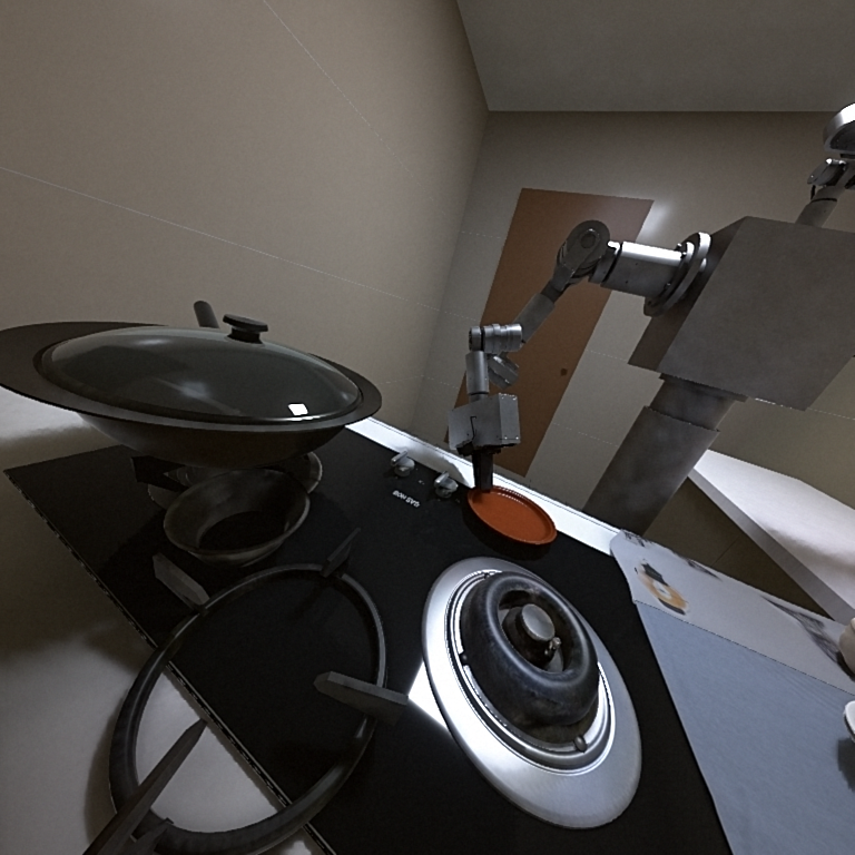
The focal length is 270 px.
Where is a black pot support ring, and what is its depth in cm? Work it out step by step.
Location: (374, 703)
Endpoints: (129, 691), (391, 691)
Size in pixels = 391 - 129 = 262 px
True size: about 17.2 cm
Depth = focal length * true size / size in pixels = 270 * 17.2 / 262 = 17.7 cm
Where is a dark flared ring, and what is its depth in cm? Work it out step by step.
Location: (192, 520)
Endpoints: (194, 555), (278, 472)
Size in pixels = sqrt((278 - 194)^2 + (555 - 472)^2) = 118 px
True size: about 12.5 cm
Depth = focal length * true size / size in pixels = 270 * 12.5 / 118 = 28.6 cm
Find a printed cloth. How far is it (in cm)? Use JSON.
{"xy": [710, 592], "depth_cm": 42.3}
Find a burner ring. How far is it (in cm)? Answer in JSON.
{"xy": [510, 669], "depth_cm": 21.7}
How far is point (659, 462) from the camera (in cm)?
66.0
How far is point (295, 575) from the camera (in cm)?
27.7
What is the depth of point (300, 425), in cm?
25.6
